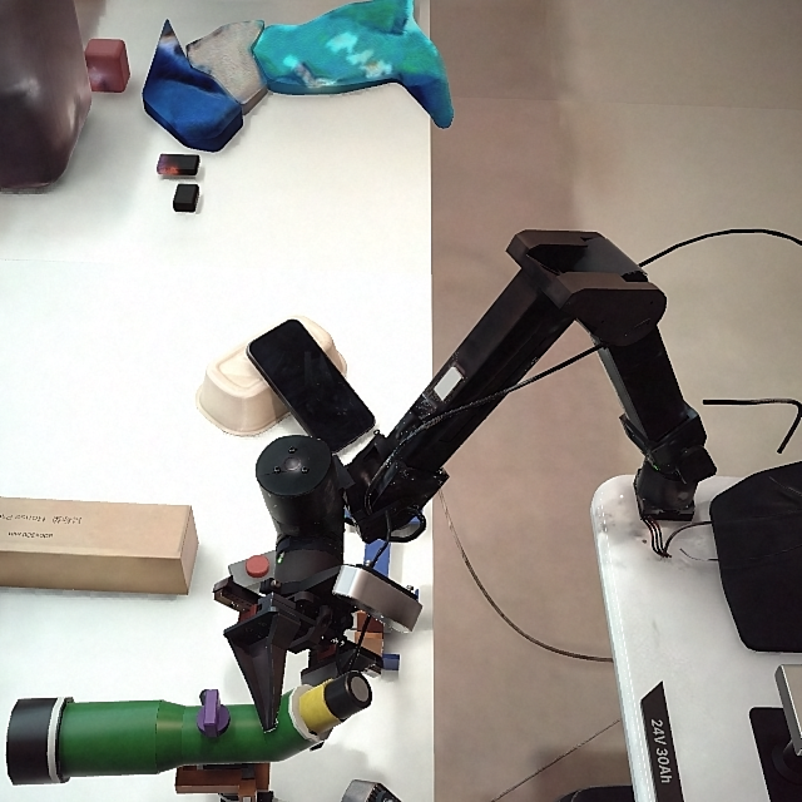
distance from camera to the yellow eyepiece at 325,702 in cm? 74.4
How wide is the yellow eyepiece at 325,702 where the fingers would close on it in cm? 3.0
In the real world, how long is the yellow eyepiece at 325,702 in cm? 5.4
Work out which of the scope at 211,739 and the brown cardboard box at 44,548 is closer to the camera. scope
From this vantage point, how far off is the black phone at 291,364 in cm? 121.2
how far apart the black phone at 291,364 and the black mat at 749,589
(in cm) 55.4
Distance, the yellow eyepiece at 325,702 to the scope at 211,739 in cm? 9.1
